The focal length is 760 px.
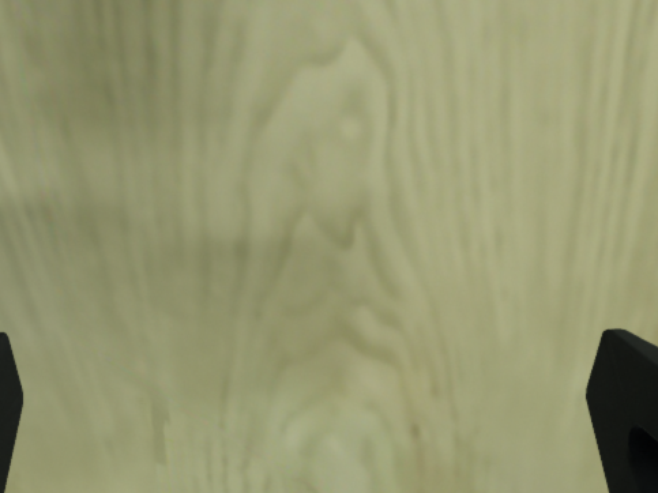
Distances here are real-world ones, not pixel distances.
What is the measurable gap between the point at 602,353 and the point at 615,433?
0.039 feet

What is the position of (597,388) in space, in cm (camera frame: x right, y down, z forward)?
(4.1, 2.2, 11.8)

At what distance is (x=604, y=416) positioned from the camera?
0.379 ft

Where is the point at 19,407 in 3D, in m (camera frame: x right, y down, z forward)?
(-0.048, 0.025, 0.116)

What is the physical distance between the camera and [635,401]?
0.345 feet

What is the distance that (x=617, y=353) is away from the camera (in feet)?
0.363

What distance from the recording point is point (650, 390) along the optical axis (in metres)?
0.101

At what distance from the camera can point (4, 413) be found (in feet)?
0.359

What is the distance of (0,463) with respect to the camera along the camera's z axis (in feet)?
0.353

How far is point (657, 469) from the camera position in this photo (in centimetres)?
10.6

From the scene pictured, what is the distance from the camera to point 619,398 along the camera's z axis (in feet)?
0.362

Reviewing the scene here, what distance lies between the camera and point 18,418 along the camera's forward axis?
0.377 feet

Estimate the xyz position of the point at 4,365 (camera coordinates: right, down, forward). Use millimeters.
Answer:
(-48, 18, 110)
